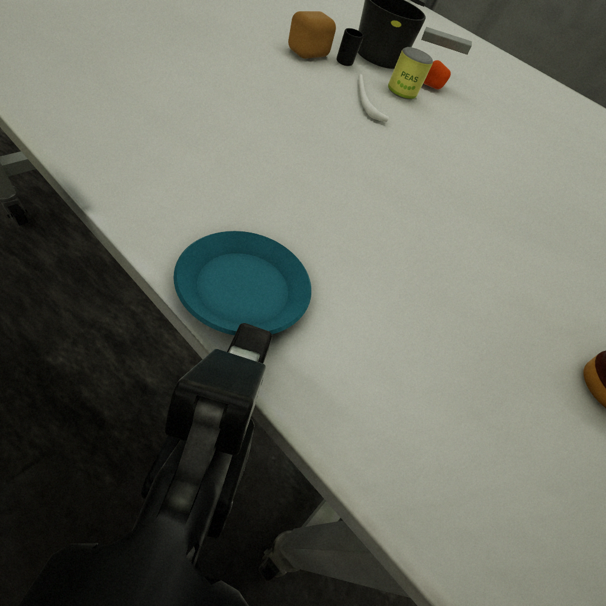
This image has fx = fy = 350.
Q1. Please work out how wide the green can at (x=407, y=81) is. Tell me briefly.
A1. For the green can at (x=407, y=81), the width is 5 cm.

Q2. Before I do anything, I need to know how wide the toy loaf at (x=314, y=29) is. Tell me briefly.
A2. Edge to edge, the toy loaf at (x=314, y=29) spans 6 cm.

